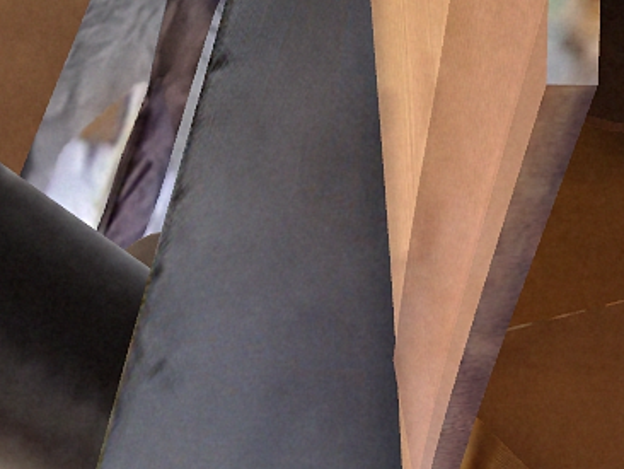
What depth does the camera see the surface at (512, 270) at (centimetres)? Approximately 15.0 cm.
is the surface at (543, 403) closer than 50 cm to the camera Yes.
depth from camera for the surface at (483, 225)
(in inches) Approximately 6.1 in.
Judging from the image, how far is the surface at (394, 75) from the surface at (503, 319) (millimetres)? Approximately 125 mm.
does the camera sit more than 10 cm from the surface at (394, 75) Yes.
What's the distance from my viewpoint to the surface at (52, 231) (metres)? Approximately 0.538 m.
